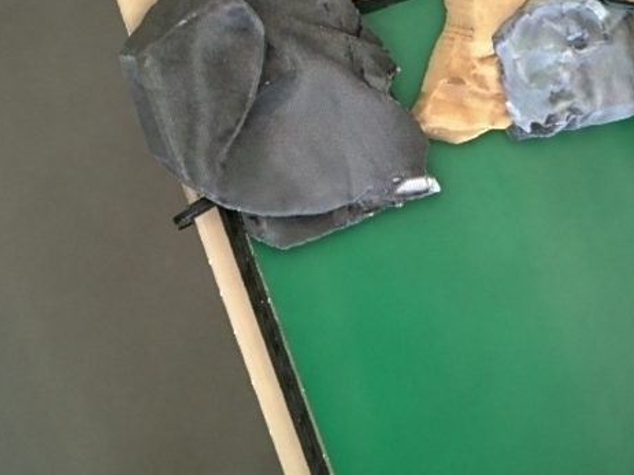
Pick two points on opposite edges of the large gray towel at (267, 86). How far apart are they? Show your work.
Real size ≈ 27.7 cm
Endpoints: (145, 135), (383, 42)
Size in pixels = √((383 − 145)² + (135 − 42)²) = 256 px
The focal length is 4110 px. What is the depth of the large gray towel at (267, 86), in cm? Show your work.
Distance from the camera = focal length × real size ÷ size in pixels = 4110 × 27.7 ÷ 256 = 444.7 cm
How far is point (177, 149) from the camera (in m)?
4.436
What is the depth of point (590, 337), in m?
4.475
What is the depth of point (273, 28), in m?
4.442
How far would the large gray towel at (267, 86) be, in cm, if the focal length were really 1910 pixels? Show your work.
Distance from the camera = focal length × real size ÷ size in pixels = 1910 × 27.7 ÷ 256 = 206.7 cm
